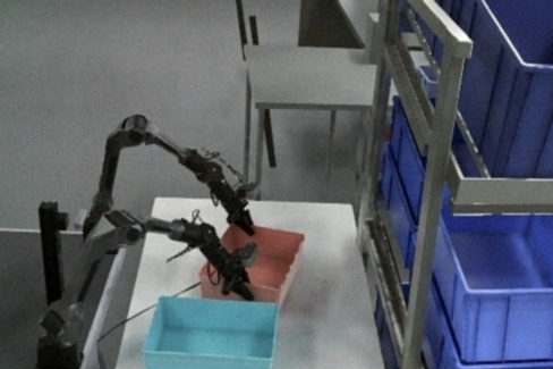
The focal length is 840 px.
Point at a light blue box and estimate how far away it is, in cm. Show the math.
Pixel: (196, 330)
Edges: (146, 338), (274, 346)
Size in the image = √((274 − 146)² + (346 − 338)²) = 128 px
Actual size ≈ 33.8 cm
Depth = focal length × actual size ÷ size in the image = 840 × 33.8 ÷ 128 = 221.8 cm
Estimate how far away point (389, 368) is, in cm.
282.0
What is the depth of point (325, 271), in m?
2.604
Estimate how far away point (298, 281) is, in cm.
254.5
